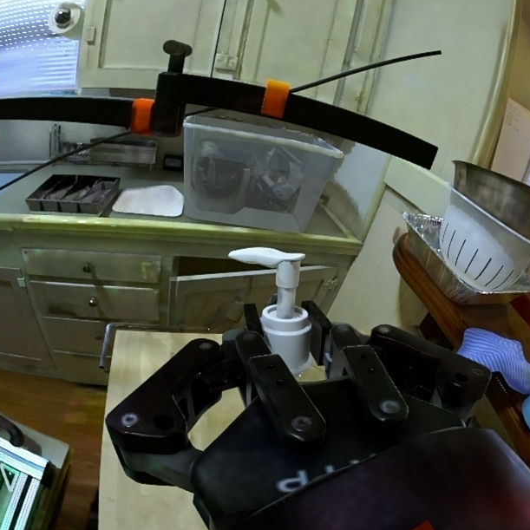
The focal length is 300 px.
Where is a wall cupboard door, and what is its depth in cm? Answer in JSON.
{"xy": [365, 37], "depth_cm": 68.3}
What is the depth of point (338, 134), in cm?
20.4
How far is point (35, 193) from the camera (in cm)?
76.5
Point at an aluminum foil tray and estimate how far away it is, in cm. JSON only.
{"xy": [419, 228], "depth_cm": 54.5}
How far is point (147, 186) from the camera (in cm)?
102.5
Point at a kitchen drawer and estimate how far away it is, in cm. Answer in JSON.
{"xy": [94, 267], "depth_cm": 84.9}
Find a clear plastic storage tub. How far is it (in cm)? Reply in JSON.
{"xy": [258, 173], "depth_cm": 77.6}
